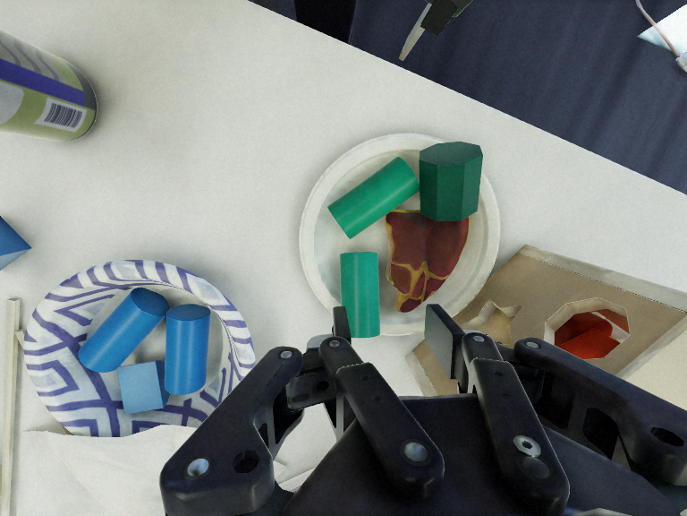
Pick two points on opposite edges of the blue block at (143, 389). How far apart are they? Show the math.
True span ≈ 3.7 cm
Edge pixels: (140, 362), (147, 410)
Span in pixels = sqrt((147 - 140)^2 + (410 - 362)^2) = 49 px
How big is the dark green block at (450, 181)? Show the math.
True span ≈ 5.3 cm
Edge pixels: (450, 142), (450, 221)
Span in pixels = 221 - 142 = 79 px
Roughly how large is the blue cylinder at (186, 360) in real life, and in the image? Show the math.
True span ≈ 6.6 cm
Edge pixels: (185, 394), (189, 303)
Span in pixels = sqrt((189 - 185)^2 + (394 - 303)^2) = 91 px
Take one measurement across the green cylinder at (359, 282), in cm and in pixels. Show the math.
True span ≈ 6.0 cm
Edge pixels: (358, 251), (361, 337)
Span in pixels = sqrt((361 - 358)^2 + (337 - 251)^2) = 86 px
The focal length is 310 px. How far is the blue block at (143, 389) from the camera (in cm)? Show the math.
Distance = focal length * true span / span in pixels = 310 * 3.7 / 49 = 23.4 cm
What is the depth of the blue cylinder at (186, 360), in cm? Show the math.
Distance = focal length * true span / span in pixels = 310 * 6.6 / 91 = 22.5 cm
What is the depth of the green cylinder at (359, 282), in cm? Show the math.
Distance = focal length * true span / span in pixels = 310 * 6.0 / 86 = 21.6 cm
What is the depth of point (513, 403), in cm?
8.2
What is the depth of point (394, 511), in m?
0.06
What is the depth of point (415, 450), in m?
0.07
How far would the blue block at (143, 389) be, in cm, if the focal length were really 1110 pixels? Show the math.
Distance = focal length * true span / span in pixels = 1110 * 3.7 / 49 = 83.8 cm
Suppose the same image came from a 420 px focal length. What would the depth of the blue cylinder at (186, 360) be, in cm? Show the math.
Distance = focal length * true span / span in pixels = 420 * 6.6 / 91 = 30.5 cm
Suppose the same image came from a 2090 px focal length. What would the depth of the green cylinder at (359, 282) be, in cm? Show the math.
Distance = focal length * true span / span in pixels = 2090 * 6.0 / 86 = 145.8 cm
